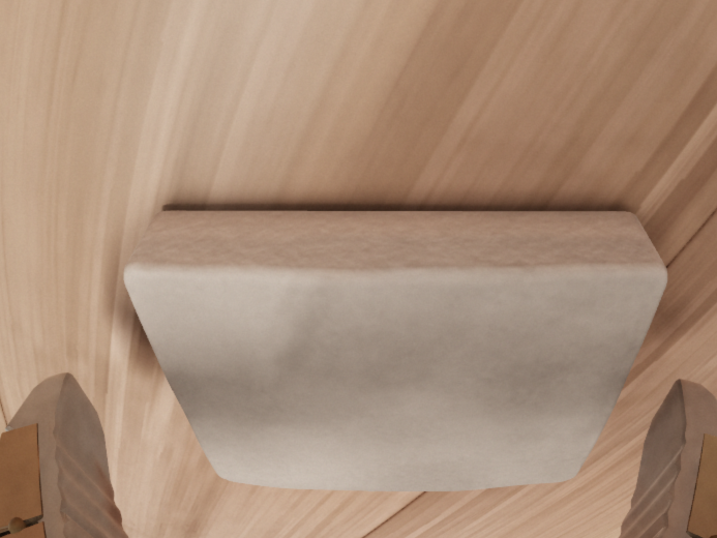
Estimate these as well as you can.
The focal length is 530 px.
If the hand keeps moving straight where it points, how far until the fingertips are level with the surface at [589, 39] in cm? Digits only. 1.2
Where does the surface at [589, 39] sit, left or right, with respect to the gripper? right
